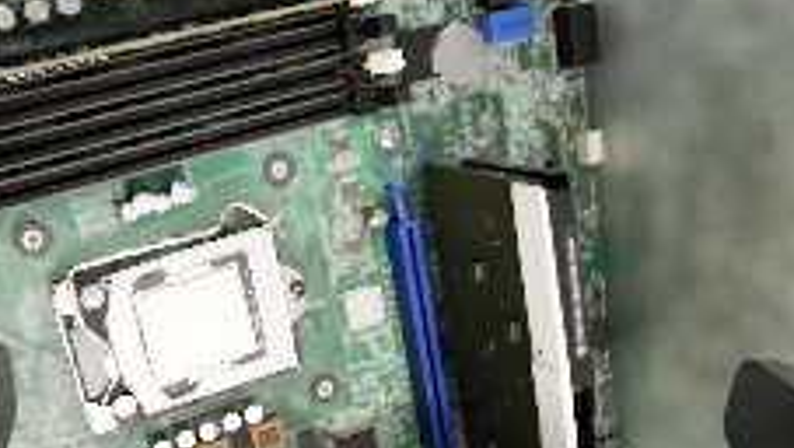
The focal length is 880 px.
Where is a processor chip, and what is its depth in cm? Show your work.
Location: (180, 316)
Opposite edges: (143, 339), (258, 308)
Span in pixels = √((258 − 143)² + (339 − 308)²) = 119 px
True span ≈ 3.7 cm
Depth = focal length × true span ÷ span in pixels = 880 × 3.7 ÷ 119 = 27.4 cm
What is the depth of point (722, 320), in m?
0.282
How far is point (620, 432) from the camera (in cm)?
34.9
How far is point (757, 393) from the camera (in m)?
0.101
